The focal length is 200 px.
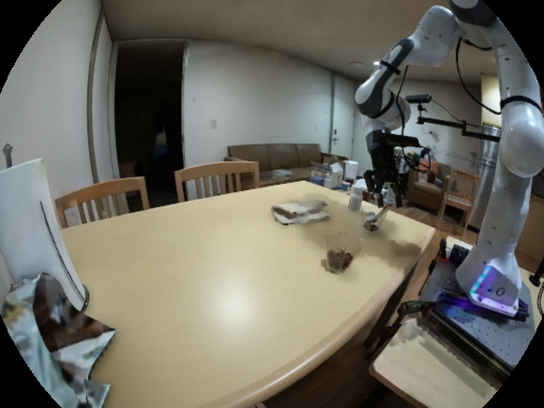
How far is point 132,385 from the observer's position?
0.145 meters

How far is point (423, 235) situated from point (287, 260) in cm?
48.5

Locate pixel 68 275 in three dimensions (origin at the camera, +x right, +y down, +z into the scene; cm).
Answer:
(-36.6, 12.9, 21.3)

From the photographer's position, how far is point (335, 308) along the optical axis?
1.030 ft

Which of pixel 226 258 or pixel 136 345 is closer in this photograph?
pixel 136 345

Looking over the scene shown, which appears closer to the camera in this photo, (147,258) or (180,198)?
(147,258)

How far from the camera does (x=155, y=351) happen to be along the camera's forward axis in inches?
8.26

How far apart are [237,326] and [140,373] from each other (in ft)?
0.572

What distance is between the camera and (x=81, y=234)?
0.480m

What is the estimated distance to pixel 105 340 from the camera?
0.186 meters

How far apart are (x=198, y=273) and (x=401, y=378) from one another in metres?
0.438

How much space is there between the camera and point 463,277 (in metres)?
0.297

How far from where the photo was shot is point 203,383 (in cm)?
17.9

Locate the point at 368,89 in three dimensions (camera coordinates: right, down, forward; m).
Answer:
(0.246, -0.292, 0.419)

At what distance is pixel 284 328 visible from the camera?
278 mm

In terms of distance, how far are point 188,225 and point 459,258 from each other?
2.776ft

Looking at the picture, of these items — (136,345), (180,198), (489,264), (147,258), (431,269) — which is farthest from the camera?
(180,198)

